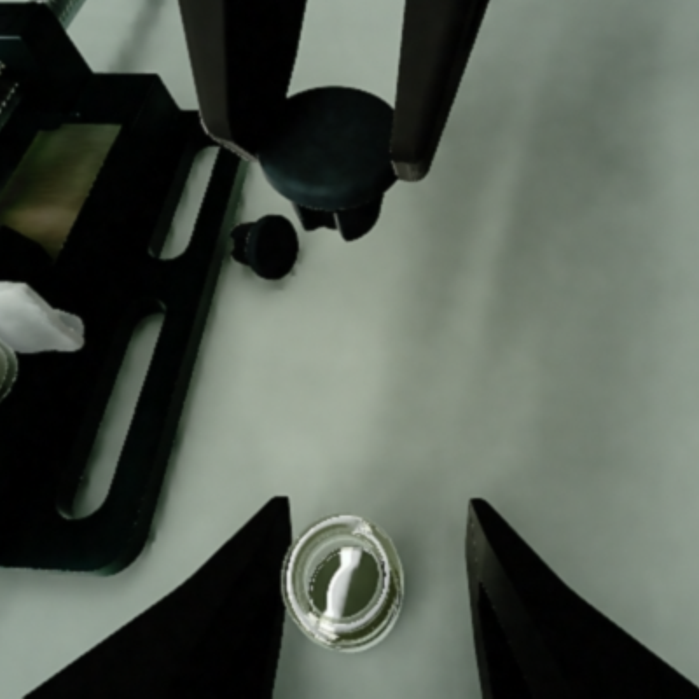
Can I get the width of the glass vial near (338, 560) (cm)? No need to be exact. Format: JSON

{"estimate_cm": 2}

Who's farther from the camera here, the black stopper near (332, 124) or the white padding strip near (30, 322)? Format: JSON

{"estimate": "white padding strip"}

depth from camera for the glass vial near (338, 560)
(in cm) No need to be exact. Format: JSON

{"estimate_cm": 12}

